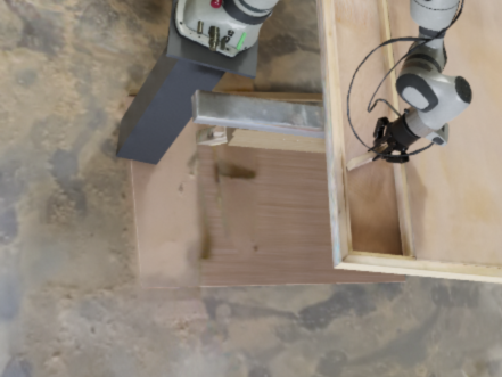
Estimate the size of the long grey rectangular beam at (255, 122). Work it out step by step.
Physical size ≈ 35.7 cm
Opposite edges: (192, 114), (324, 132)
Size in pixels = √((324 − 192)² + (132 − 114)²) = 133 px
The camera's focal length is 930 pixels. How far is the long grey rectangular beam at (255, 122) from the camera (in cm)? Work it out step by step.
Depth = focal length × physical size ÷ size in pixels = 930 × 35.7 ÷ 133 = 249.6 cm
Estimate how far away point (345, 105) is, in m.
2.53
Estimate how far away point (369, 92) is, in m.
2.59
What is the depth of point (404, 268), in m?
2.34
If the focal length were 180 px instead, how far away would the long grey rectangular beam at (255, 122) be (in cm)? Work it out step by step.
Depth = focal length × physical size ÷ size in pixels = 180 × 35.7 ÷ 133 = 48.3 cm
